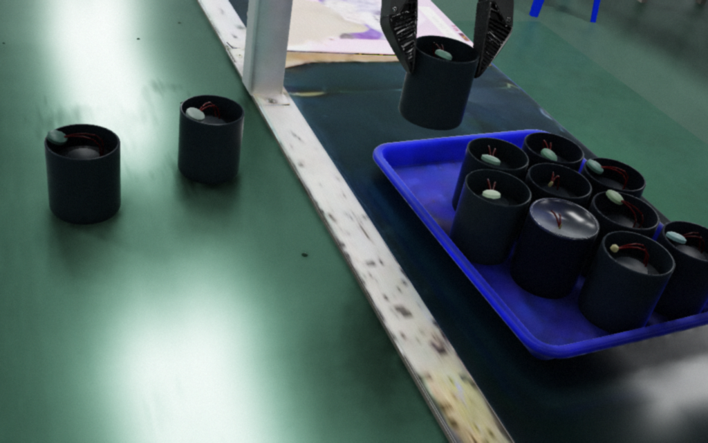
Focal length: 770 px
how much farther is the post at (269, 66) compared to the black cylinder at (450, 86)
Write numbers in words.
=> Two hundred thirty millimetres.
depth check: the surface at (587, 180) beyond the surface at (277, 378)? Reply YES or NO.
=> YES.
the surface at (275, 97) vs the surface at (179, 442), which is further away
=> The surface at (275, 97).
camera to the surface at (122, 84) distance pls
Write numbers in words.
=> Nine hundred twenty-one millimetres.
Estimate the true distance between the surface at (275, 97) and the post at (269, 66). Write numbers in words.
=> Thirty-eight millimetres.
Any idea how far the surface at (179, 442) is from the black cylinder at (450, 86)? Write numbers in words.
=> Three hundred eighty-two millimetres.
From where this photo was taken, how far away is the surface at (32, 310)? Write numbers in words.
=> Five hundred ninety-eight millimetres.
